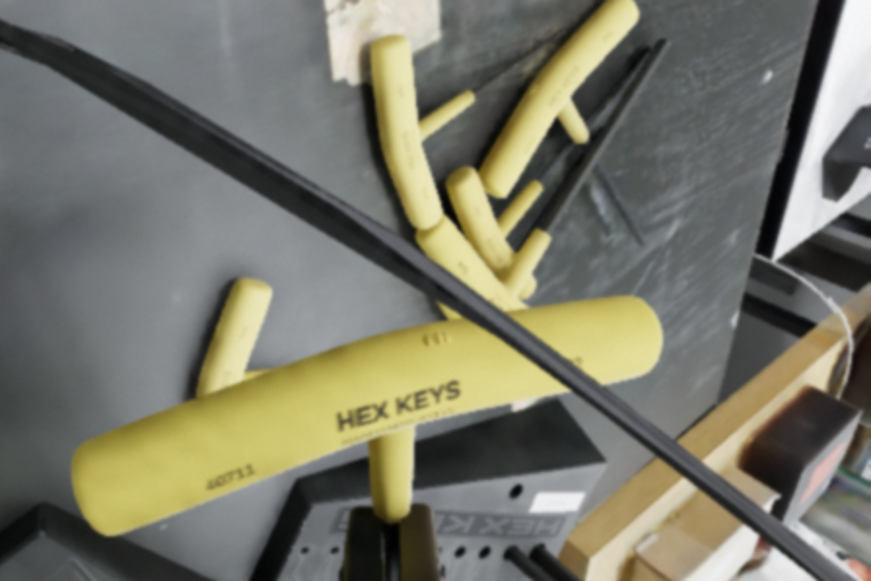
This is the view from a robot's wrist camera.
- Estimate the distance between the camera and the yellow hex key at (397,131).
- 26.1 cm
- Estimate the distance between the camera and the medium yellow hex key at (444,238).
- 29.6 cm
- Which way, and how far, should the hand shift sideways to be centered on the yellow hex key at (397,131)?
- Right by 0.5 cm
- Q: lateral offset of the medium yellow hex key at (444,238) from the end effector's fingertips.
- Right by 2.5 cm
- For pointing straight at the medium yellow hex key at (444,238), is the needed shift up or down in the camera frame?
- Up
